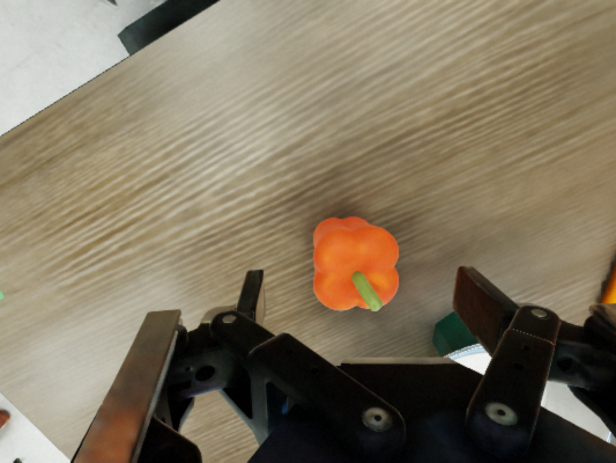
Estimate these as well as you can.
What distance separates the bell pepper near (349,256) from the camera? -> roughly 17.3 centimetres
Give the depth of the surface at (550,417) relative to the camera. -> roughly 8.0 centimetres
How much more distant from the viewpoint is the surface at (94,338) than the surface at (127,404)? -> roughly 17.6 centimetres
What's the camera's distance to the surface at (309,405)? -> roughly 7.8 centimetres
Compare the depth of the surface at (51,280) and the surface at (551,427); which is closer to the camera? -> the surface at (551,427)
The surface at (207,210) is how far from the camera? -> roughly 22.3 centimetres
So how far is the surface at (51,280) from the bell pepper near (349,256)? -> roughly 20.3 centimetres
